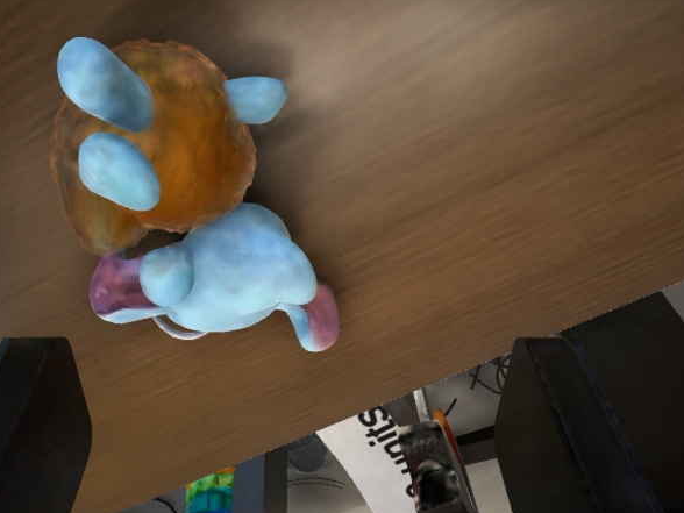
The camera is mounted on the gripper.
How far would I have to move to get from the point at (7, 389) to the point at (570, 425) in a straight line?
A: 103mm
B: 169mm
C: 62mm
C
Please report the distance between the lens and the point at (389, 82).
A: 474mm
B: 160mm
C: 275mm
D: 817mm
B
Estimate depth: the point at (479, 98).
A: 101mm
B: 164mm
B
